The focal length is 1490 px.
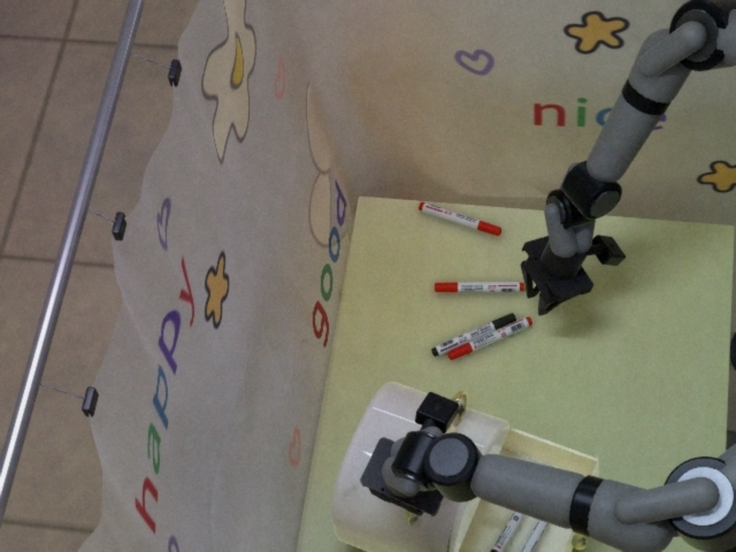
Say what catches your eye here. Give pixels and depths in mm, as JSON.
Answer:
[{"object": "black capped marker", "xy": [461, 340], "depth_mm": 2270}, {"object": "red capped marker", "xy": [466, 286], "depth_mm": 2313}]

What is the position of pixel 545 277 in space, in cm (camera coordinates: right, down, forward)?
(25.3, 0.2, 212.2)

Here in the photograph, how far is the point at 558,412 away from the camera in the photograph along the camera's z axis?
2216mm

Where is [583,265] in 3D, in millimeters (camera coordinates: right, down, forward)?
(337, -17, 2330)

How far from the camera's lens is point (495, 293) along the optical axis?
2320 millimetres

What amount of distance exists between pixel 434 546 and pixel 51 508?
51.45 inches

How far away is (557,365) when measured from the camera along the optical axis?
2.253m

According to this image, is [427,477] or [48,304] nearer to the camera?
[48,304]

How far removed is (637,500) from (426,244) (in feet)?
2.969

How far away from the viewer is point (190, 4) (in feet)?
11.868

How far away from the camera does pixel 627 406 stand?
87.00 inches

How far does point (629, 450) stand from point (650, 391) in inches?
3.92

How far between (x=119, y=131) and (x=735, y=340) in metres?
1.466

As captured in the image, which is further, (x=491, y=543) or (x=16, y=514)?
(x=16, y=514)

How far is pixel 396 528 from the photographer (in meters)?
1.955

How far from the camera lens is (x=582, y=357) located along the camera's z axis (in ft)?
7.398

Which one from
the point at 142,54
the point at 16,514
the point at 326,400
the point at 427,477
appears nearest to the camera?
the point at 427,477

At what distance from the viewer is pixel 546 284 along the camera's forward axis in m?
2.132
